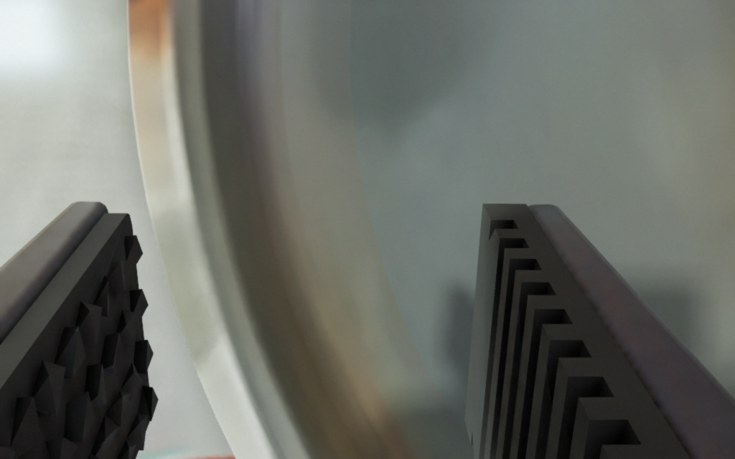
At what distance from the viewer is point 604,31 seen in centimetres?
21.7

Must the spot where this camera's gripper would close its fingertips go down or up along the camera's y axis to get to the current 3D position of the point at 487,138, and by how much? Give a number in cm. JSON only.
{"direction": "up", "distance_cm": 3.5}

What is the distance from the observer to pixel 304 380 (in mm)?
213

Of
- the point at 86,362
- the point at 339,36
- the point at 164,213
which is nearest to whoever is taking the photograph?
the point at 86,362

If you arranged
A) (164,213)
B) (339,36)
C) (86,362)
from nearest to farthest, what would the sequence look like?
(86,362) → (164,213) → (339,36)

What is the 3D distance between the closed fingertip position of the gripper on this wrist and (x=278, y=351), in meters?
0.14

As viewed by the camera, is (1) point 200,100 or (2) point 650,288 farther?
(2) point 650,288

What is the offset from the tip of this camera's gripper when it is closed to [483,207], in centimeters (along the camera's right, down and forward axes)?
(1.5, -1.1, -0.4)

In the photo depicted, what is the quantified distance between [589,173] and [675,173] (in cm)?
2.6

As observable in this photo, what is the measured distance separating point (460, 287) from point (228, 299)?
7.0cm

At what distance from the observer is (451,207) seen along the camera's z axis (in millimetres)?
220

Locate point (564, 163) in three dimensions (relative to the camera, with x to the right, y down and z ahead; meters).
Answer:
(0.058, -0.019, 0.221)

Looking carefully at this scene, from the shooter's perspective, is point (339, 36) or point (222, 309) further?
point (339, 36)

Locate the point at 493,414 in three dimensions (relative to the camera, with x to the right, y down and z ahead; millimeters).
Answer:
(11, 16, 63)

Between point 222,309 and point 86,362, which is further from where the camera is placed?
point 222,309

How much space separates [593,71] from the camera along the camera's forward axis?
218 mm

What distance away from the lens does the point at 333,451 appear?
21.4 centimetres

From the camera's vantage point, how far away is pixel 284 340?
21.0 cm

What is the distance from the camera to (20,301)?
0.05 meters

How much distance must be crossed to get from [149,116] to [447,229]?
0.09m

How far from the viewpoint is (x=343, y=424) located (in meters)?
0.22

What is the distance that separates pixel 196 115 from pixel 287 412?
0.08 m

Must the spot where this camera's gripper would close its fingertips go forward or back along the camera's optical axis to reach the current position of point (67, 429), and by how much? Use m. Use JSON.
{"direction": "back", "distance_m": 0.021}

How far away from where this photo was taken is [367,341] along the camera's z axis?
22.4cm

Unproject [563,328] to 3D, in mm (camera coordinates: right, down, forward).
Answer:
(12, 6, 48)

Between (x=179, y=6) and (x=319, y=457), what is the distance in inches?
4.90

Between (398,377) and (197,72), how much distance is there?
106 millimetres
